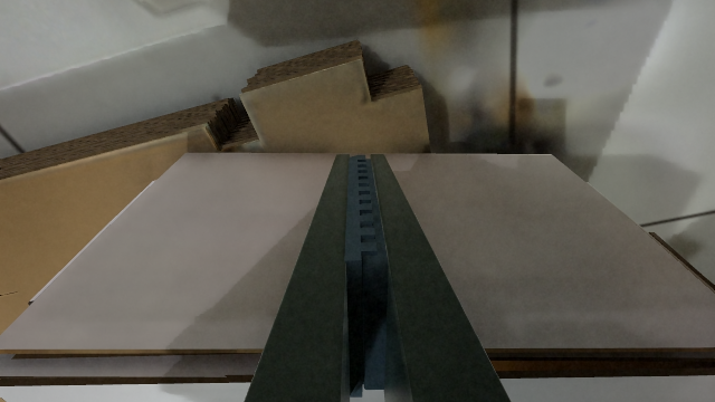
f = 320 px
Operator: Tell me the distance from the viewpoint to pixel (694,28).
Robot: 171 mm.
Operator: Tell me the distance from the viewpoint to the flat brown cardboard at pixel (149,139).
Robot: 157 mm.
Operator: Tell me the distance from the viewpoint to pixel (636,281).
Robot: 89 mm.
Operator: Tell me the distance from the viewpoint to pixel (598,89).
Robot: 189 mm.
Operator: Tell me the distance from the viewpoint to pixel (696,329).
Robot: 77 mm.
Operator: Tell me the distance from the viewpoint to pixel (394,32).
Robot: 170 mm.
